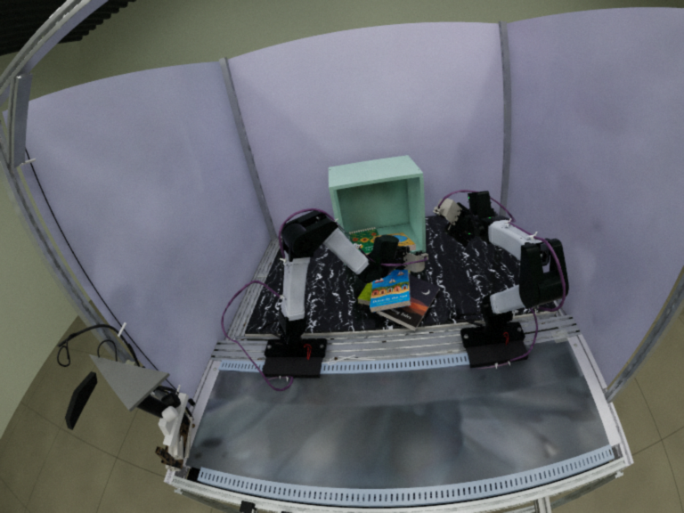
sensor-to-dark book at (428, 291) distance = 1.024 meters.
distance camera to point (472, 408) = 0.670 meters.
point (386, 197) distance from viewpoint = 1.356 meters.
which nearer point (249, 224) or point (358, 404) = Point (358, 404).
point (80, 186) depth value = 0.493 meters.
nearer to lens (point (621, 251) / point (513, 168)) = Point (621, 251).
